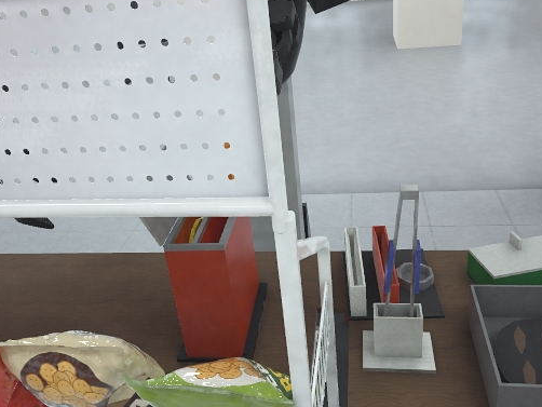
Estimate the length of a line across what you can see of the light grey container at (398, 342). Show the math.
Actual size ≈ 8.5 cm
Edge pixels: (399, 303), (399, 372)
Size in pixels = 372 - 303 = 69 px
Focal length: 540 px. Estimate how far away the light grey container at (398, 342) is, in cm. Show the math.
Distance from the camera = focal length · actual size / size in pixels = 540 · 8.5 / 69 = 66.5 cm
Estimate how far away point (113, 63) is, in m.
0.382
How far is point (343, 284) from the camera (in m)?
0.864
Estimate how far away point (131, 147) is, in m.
0.411
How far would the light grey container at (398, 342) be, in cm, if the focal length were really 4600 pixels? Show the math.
Distance from the camera = focal length · actual size / size in pixels = 4600 · 8.5 / 69 = 566.7 cm
